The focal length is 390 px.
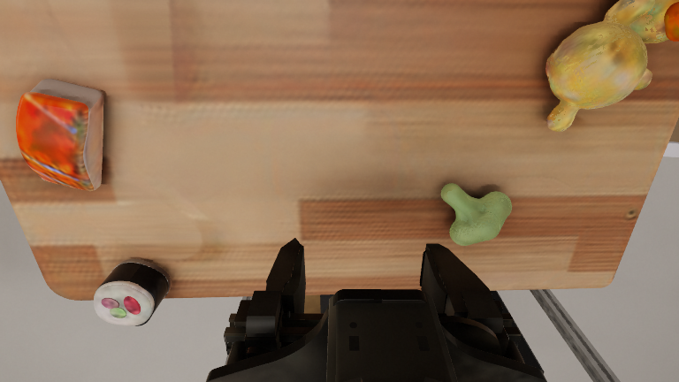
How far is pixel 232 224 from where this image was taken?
0.809 feet

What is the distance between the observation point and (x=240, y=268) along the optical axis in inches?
10.33

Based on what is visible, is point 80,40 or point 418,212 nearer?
point 80,40

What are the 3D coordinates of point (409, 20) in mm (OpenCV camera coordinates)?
(35, -86, 197)

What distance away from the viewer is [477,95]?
0.707 feet

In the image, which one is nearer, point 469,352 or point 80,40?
point 469,352

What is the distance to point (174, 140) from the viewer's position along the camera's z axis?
0.723 ft

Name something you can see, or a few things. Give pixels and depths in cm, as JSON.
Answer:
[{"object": "yellow plush duck", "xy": [609, 77], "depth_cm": 17.5}, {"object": "orange salmon sushi", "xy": [44, 141], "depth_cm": 19.1}, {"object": "green broccoli", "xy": [478, 212], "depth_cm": 22.7}]

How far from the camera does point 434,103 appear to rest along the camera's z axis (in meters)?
0.217

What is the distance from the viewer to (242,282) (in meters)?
0.268

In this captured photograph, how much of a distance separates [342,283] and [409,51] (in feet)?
0.514

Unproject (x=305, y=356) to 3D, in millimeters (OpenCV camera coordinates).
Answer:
(-10, 47, 110)

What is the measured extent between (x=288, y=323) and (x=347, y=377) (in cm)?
5.9

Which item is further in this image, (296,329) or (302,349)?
(296,329)

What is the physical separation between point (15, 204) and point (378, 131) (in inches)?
8.73

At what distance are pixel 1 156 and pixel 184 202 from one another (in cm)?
10.2

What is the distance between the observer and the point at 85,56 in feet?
0.652

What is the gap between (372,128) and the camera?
0.728 ft
